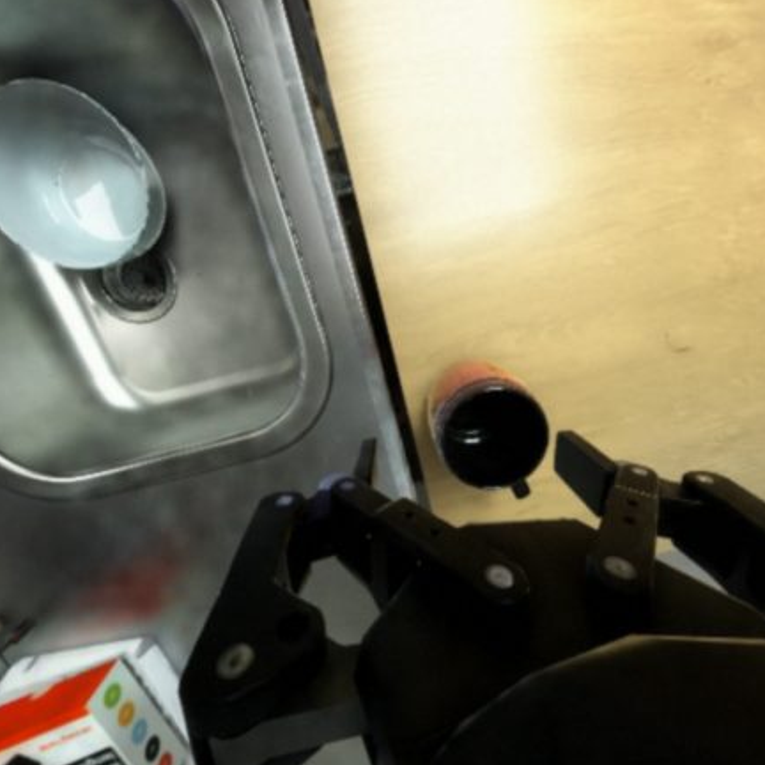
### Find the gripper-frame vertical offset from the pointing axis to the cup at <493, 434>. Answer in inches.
down 3 inches

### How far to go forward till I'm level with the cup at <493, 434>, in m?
0.17 metres

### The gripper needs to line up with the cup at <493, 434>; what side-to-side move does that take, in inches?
right 3 inches

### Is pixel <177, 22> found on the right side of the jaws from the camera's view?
no

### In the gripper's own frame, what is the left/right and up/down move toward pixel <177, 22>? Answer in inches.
left 9 inches, then up 12 inches

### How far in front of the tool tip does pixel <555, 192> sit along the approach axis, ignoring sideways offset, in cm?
18 centimetres

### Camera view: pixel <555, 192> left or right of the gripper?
right

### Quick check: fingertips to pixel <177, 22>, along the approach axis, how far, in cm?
24 centimetres

